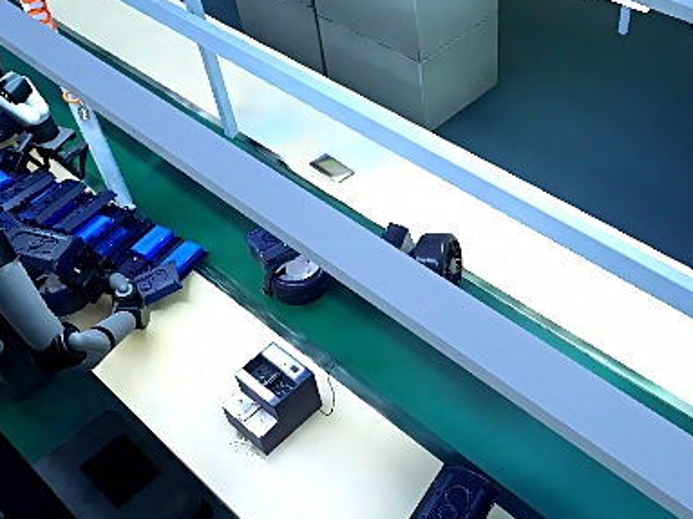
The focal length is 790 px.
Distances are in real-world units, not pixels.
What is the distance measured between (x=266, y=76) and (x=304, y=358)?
0.69 m

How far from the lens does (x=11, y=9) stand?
1.52 metres

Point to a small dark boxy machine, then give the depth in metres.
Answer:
[268, 416], 1.657 metres

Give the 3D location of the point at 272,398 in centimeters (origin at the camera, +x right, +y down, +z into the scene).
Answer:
(-14.8, 28.2, 161.6)

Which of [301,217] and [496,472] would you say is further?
[496,472]

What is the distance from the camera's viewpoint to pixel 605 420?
2.540 feet

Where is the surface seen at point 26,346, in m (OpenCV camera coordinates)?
(-1.053, 0.289, 2.738)

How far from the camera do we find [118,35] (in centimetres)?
295.7

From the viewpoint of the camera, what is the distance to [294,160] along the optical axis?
234.4cm

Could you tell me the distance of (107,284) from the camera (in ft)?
6.27

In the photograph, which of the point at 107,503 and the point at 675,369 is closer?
the point at 675,369

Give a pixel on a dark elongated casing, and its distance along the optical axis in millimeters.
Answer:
[33, 245], 1934 millimeters

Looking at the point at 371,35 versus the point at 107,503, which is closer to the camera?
the point at 107,503

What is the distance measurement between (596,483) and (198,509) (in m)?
1.24

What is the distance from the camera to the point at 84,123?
2080 mm

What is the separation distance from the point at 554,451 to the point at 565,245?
43.8 centimetres

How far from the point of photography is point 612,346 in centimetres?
174.0

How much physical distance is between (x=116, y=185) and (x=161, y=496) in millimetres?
877

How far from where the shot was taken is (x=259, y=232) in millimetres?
1865
